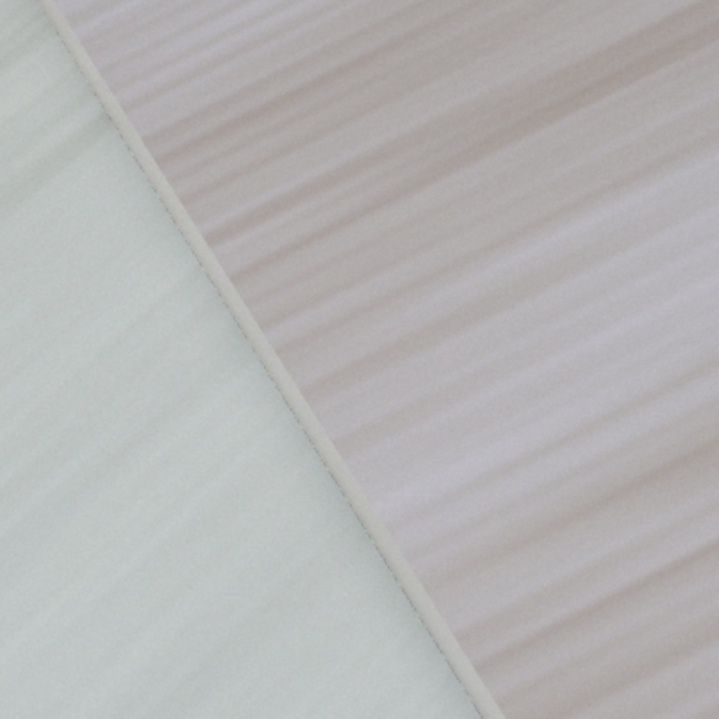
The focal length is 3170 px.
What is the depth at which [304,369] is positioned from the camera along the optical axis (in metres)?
0.314

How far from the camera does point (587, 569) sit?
0.919 ft

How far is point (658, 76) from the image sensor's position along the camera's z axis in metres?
0.332

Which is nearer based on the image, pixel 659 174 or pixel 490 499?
pixel 490 499

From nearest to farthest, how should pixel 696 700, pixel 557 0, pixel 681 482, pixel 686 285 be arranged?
pixel 696 700 < pixel 681 482 < pixel 686 285 < pixel 557 0

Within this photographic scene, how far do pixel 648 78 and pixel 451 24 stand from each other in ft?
0.094

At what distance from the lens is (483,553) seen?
0.938ft

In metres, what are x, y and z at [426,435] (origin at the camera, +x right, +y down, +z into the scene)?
(0.006, 0.007, 0.301)

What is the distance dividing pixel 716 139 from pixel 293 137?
4.9 cm

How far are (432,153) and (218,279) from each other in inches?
1.12

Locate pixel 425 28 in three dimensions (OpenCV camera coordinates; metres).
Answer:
(0.007, -0.037, 0.352)

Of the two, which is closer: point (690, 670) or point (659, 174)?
point (690, 670)

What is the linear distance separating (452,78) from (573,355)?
0.170 ft

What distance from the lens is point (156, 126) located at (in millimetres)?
355

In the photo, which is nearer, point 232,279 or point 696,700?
point 696,700

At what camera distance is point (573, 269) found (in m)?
0.312

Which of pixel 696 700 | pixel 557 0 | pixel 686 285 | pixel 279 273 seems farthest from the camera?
pixel 557 0

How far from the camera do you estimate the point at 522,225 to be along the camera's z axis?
0.320 metres

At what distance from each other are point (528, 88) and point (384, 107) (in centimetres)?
1.6

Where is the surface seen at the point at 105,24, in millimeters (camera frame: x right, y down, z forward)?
(-30, -40, 374)

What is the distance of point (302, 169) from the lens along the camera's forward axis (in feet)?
1.114

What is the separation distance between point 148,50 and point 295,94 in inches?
0.97

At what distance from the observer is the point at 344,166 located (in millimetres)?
337
